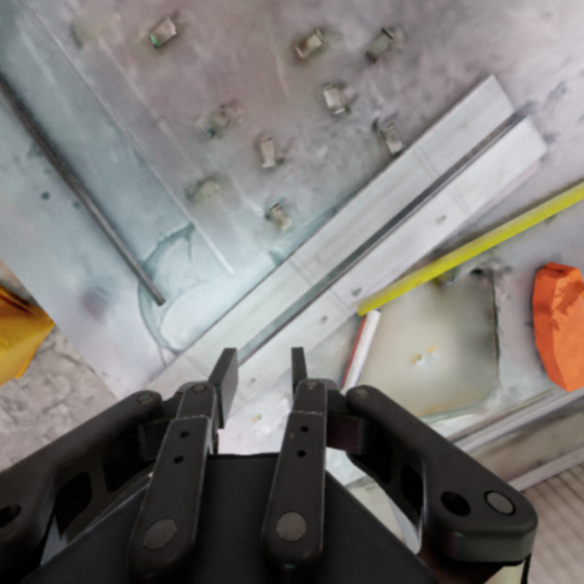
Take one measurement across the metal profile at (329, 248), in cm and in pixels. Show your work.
True span ≈ 2.6 cm
Endpoints: (315, 231), (341, 262)
Span in the image = √((341 − 315)² + (262 − 231)²) = 40 px
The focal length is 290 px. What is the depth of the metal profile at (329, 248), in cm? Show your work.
Distance = focal length × true span ÷ span in the image = 290 × 2.6 ÷ 40 = 18.9 cm
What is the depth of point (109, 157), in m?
0.180
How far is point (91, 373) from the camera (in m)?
1.141
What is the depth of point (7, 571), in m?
0.061
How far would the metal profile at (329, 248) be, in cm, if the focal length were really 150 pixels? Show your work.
Distance = focal length × true span ÷ span in the image = 150 × 2.6 ÷ 40 = 9.8 cm
